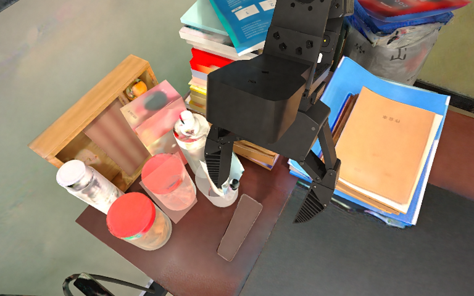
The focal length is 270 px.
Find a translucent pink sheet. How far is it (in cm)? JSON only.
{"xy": [176, 199], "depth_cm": 46.0}
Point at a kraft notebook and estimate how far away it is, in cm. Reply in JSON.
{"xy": [383, 129], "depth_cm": 50.5}
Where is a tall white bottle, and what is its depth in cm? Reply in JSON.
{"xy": [97, 194], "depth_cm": 40.9}
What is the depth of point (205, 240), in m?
0.494
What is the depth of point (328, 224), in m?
0.488
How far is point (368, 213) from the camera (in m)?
0.492
